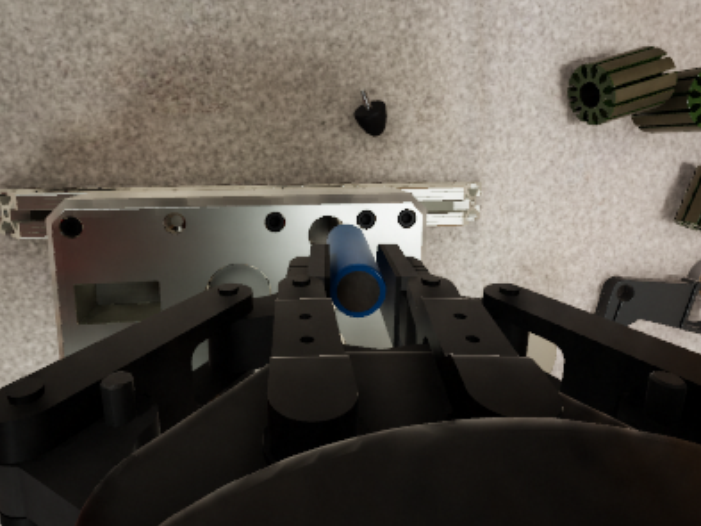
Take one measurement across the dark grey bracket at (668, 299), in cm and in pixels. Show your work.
Real span ≈ 3.2 cm
Opposite edges: (665, 324), (671, 279)
Span in pixels = √((671 − 665)² + (324 − 279)²) = 45 px
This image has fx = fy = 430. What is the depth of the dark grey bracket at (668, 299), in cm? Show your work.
Depth = focal length × real span / span in pixels = 430 × 3.2 / 45 = 30.6 cm
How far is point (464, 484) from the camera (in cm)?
2.2
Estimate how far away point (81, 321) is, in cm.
20.7
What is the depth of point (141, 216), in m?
0.201
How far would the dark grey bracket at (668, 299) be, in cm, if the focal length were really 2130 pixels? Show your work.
Depth = focal length × real span / span in pixels = 2130 × 3.2 / 45 = 151.5 cm
